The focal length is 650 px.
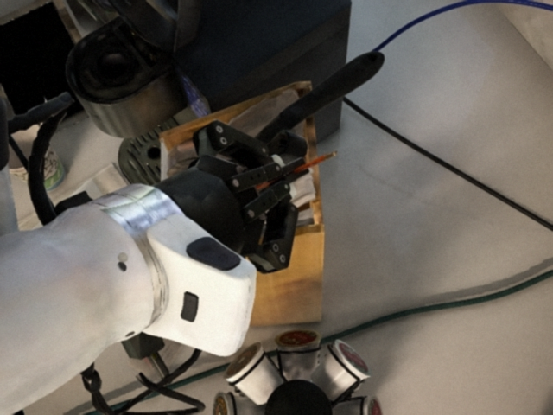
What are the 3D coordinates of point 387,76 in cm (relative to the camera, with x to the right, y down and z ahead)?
(19.5, -23.0, 113.5)

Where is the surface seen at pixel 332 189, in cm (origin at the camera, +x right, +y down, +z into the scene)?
(9.2, -2.9, 106.2)

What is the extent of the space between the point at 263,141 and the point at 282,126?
0.026 metres

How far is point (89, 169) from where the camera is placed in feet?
3.606

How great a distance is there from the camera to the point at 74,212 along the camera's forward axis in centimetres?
37.9

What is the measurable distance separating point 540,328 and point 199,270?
2.457ft

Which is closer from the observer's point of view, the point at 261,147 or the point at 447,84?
the point at 261,147

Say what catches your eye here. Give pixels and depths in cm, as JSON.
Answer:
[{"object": "coffee pod carousel", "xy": [318, 403], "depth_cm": 61.6}, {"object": "black serving spoon", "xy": [317, 99], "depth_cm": 64.0}, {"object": "dark cable", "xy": [467, 301], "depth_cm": 96.0}]

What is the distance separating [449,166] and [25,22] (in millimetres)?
842

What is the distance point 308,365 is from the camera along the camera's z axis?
26.62 inches

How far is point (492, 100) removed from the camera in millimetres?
1107

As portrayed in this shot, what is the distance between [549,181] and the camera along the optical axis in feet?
3.438

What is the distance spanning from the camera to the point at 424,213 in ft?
3.407

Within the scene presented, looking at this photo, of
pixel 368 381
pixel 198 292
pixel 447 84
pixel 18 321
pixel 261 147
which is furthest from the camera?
pixel 447 84

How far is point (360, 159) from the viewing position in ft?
3.542

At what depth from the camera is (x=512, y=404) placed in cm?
92.6

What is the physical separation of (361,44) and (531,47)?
0.299 metres

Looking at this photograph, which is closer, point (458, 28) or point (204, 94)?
point (204, 94)
